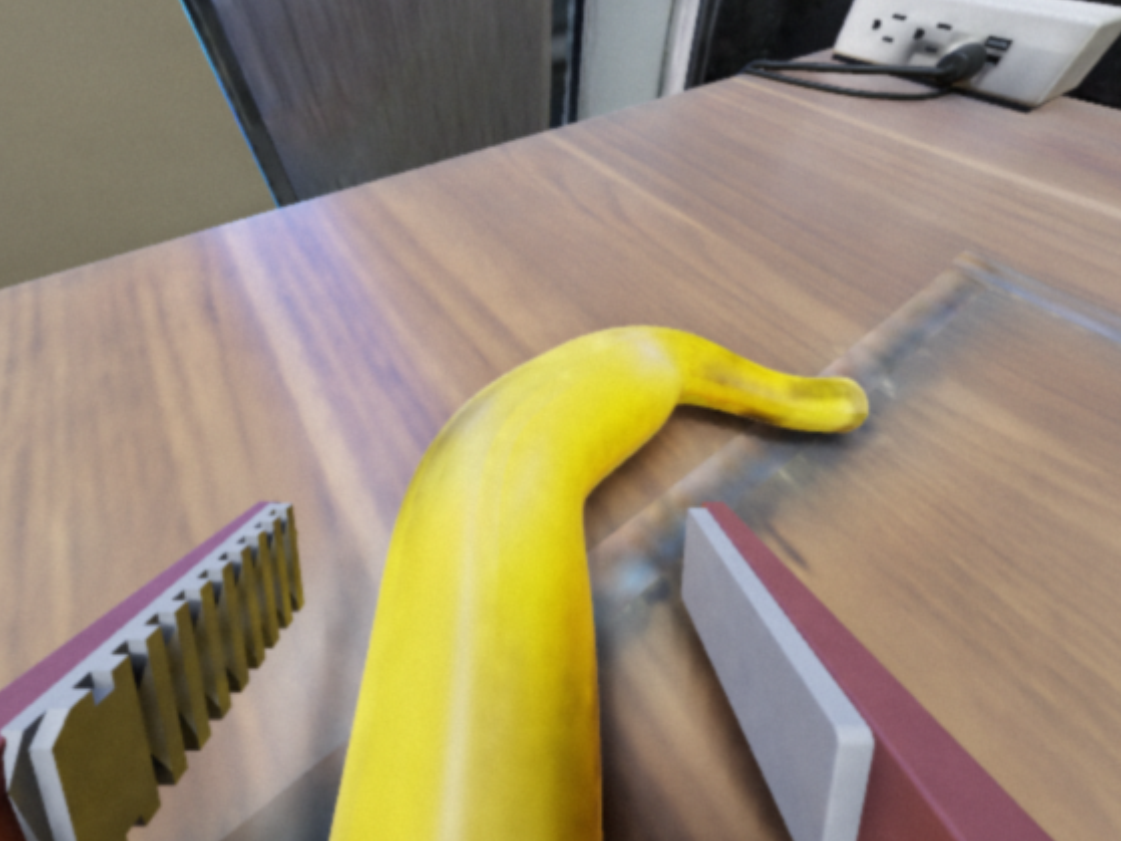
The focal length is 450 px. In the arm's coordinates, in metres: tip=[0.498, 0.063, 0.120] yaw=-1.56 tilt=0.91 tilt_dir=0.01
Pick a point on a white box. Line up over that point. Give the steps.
White box: at (929, 21)
Spot straight below the gripper: (500, 593)
Offset right in the image: about 0.276 m
Offset up in the image: about 0.349 m
Image right, in the arm's axes = (cos(yaw), sin(yaw)) = (cos(-1.56), sin(-1.56)) = (0.011, -1.000)
Image up, in the arm's axes = (-sin(yaw), cos(yaw)) = (1.000, 0.011)
Move = offset right * image right + offset up * image up = 0.276 * (0.011, -1.000) + 0.349 * (1.000, 0.011) = (0.352, -0.272) m
Target = tip + move = (0.498, 0.063) + (0.352, -0.272) = (0.850, -0.209) m
Length of the move = sqrt(0.352^2 + (-0.272)^2) = 0.445 m
Lined up before the move (within 0.02 m)? 0.445 >= 0.02, so no
